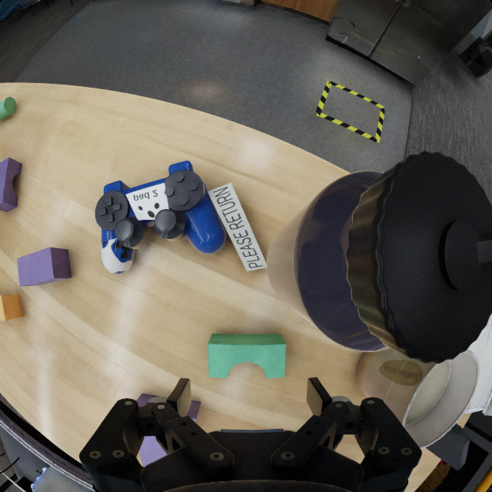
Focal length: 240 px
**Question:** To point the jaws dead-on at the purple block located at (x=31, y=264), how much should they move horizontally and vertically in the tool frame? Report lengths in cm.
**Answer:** Move 26.6 cm to the left and 8.7 cm up.

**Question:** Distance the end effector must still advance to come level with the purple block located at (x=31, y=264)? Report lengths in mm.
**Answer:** Approx. 37 mm.

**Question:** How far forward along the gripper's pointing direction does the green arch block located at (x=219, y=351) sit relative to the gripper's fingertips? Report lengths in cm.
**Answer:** About 4.3 cm.

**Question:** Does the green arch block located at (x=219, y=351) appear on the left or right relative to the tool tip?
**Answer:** Should be left.

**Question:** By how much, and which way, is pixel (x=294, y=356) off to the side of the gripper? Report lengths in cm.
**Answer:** About 5.1 cm to the right, I think.

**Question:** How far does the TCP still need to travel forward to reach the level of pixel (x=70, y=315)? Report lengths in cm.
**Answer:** Pixel (x=70, y=315): 7.5 cm.

